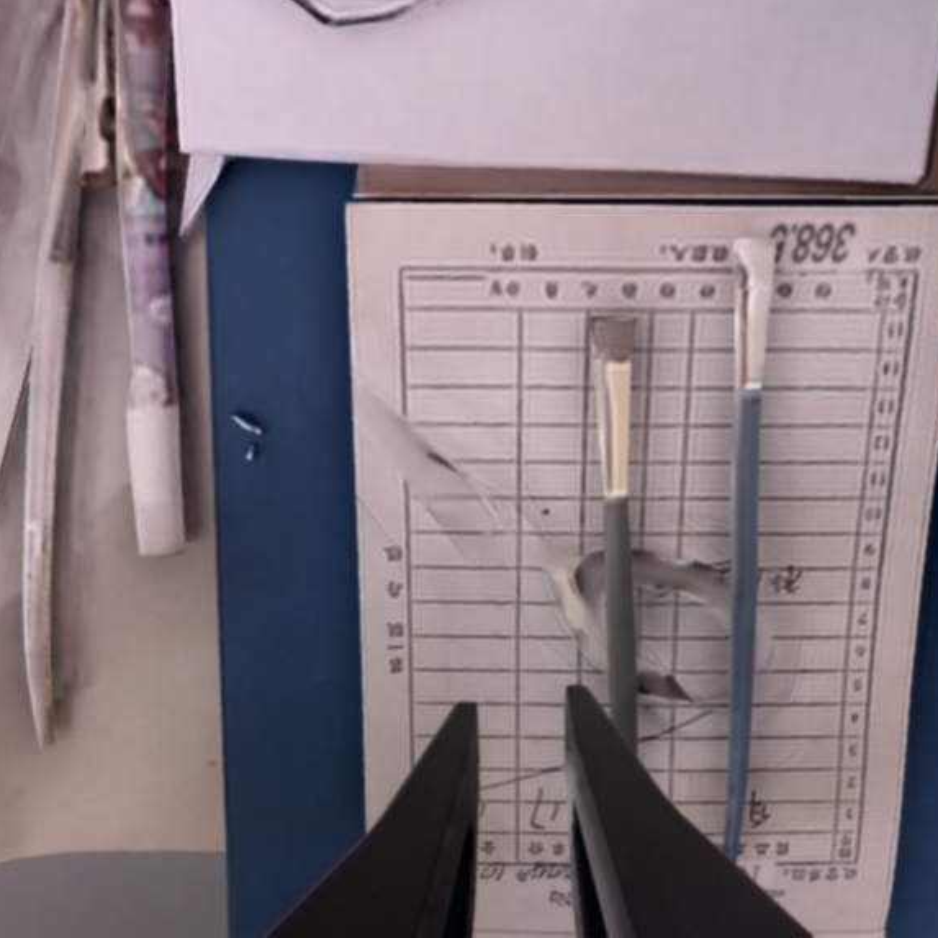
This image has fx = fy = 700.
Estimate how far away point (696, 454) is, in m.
0.147
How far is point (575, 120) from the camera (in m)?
0.136
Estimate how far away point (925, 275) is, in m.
0.139
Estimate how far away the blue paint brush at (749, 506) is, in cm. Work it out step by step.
Real size ≈ 12.1 cm
Endpoints: (745, 795), (754, 237)
Apparent size = √((754 − 745)² + (795 − 237)²) = 558 px
Depth = focal length × real size / apparent size = 700 × 12.1 / 558 = 15.2 cm
